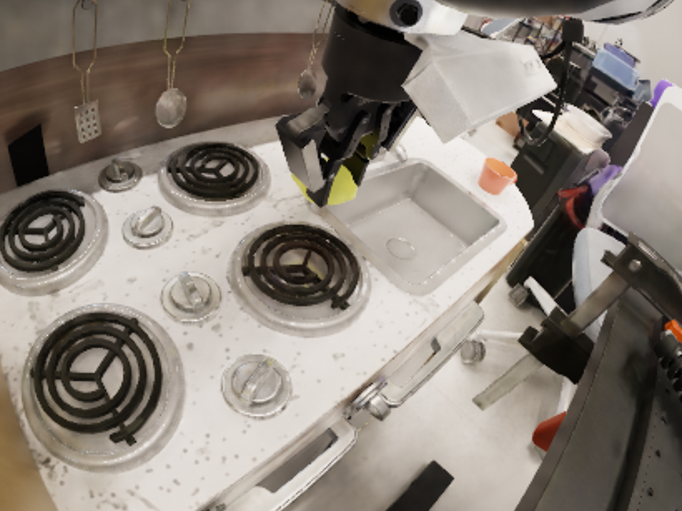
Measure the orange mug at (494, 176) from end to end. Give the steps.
True size ~ 5.3 cm
Edge pixels: (482, 164), (506, 188)
Apparent size = sqrt((506 - 482)**2 + (188 - 164)**2) = 34 px
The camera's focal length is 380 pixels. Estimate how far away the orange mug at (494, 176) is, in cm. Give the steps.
Depth = focal length * true size / apparent size = 380 * 5.3 / 34 = 59.2 cm
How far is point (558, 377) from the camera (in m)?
1.11
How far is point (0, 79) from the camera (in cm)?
19.6
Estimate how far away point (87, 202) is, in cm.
29.2
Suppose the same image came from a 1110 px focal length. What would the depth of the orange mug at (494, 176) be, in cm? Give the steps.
Depth = focal length * true size / apparent size = 1110 * 5.3 / 34 = 173.0 cm
